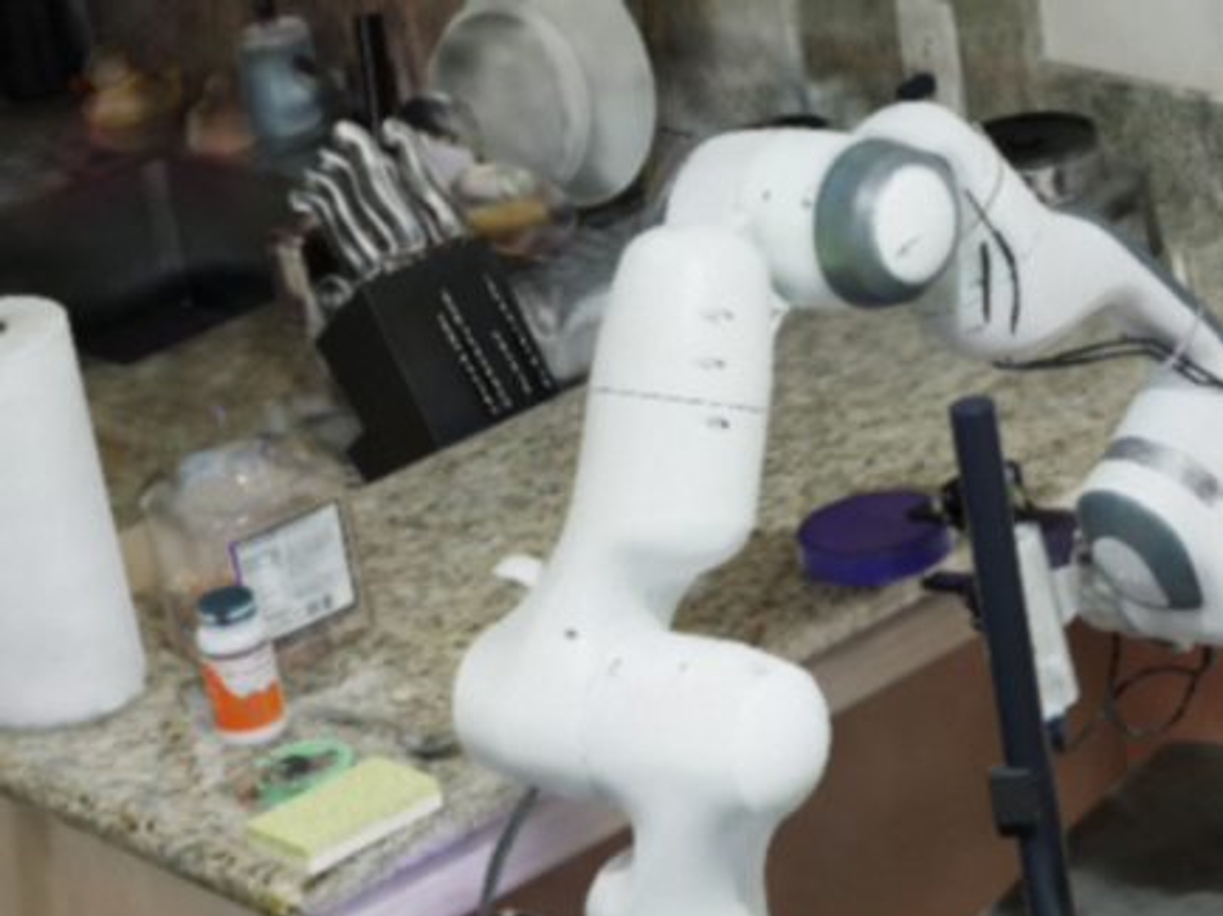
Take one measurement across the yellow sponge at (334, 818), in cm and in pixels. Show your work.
Actual size ≈ 12.2 cm
Edges: (264, 856), (423, 772)
Size in pixels = √((423 - 264)² + (856 - 772)²) = 180 px
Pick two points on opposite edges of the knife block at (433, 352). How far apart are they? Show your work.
Actual size ≈ 16.3 cm
Edges: (343, 394), (521, 312)
Size in pixels = √((521 - 343)² + (394 - 312)²) = 196 px
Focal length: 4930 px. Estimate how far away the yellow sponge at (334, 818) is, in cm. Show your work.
Distance from the camera = focal length × actual size / size in pixels = 4930 × 12.2 / 180 = 334.1 cm
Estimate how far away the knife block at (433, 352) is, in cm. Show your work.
Distance from the camera = focal length × actual size / size in pixels = 4930 × 16.3 / 196 = 410.0 cm
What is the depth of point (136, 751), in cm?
347.8
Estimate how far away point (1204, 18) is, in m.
4.053
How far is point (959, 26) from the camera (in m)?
4.261
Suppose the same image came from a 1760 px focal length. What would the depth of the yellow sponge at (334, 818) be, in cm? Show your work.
Distance from the camera = focal length × actual size / size in pixels = 1760 × 12.2 / 180 = 119.3 cm
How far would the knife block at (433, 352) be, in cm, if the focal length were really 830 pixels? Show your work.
Distance from the camera = focal length × actual size / size in pixels = 830 × 16.3 / 196 = 69.0 cm
